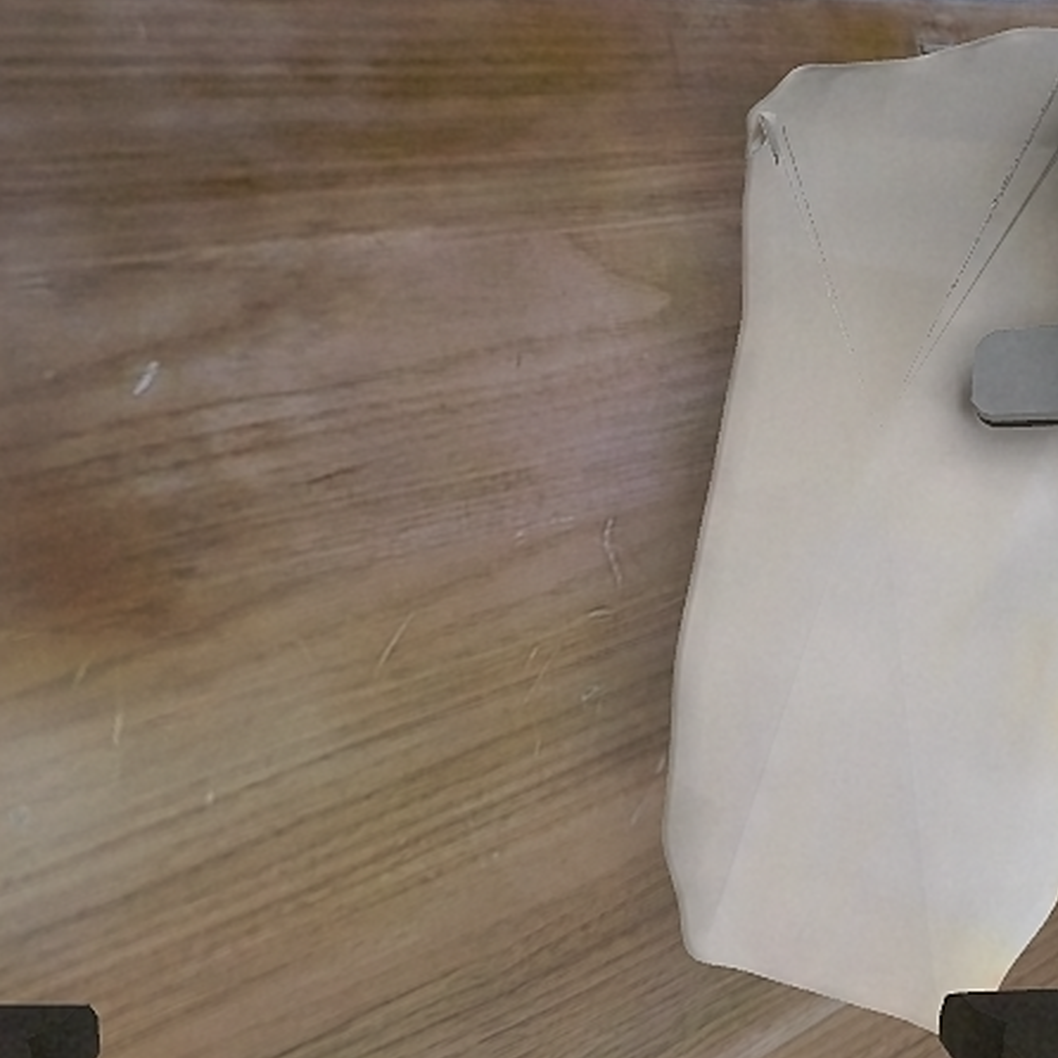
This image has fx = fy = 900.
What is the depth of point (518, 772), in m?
0.264
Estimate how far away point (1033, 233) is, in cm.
19.3
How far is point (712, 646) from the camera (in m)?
0.212
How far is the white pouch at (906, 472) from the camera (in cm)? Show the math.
Real size ≈ 21.4 cm
Endpoints: (855, 1005), (947, 47)
Size in pixels = √((947 − 855)² + (1005 − 47)²) = 962 px
Depth = focal length × real size ÷ size in pixels = 900 × 21.4 ÷ 962 = 20.0 cm
